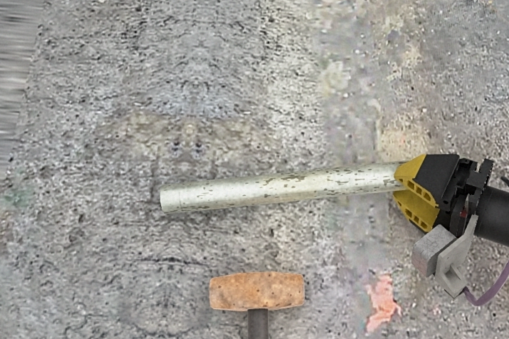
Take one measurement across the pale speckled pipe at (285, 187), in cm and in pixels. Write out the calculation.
Real size ≈ 3.3 cm
Endpoints: (284, 172), (287, 201)
Size in pixels = sqrt((287 - 284)^2 + (201 - 172)^2) = 29 px
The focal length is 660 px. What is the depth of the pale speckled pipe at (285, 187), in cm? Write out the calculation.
Depth = focal length * real size / size in pixels = 660 * 3.3 / 29 = 75.1 cm
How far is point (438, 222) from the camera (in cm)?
73.6
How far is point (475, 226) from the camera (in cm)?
69.9
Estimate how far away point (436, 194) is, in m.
0.683
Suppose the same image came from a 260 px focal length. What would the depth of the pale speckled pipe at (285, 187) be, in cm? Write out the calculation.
Depth = focal length * real size / size in pixels = 260 * 3.3 / 29 = 29.6 cm
